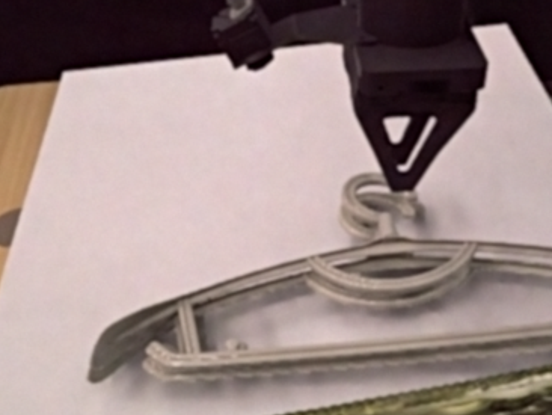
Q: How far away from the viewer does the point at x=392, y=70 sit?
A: 38.6 cm
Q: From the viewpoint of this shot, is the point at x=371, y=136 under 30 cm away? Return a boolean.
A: false
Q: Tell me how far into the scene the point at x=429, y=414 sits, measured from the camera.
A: 37.0 cm
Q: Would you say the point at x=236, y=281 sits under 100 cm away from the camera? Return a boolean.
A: true
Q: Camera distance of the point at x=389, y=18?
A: 39.8 cm
